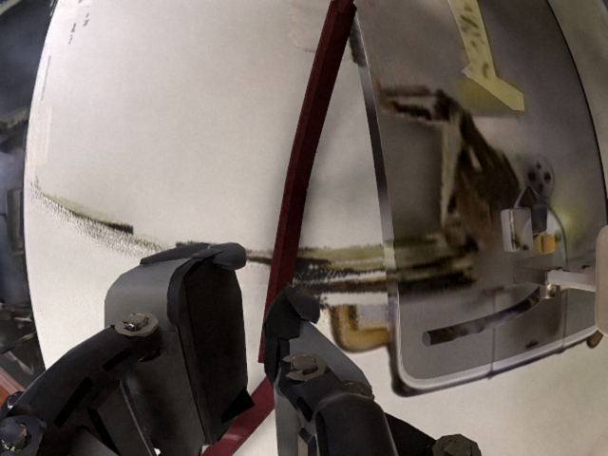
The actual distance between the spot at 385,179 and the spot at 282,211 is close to 56 millimetres.
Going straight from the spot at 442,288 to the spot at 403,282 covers 23 millimetres.
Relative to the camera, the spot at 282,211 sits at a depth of 147 millimetres.
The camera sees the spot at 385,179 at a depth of 158 millimetres.
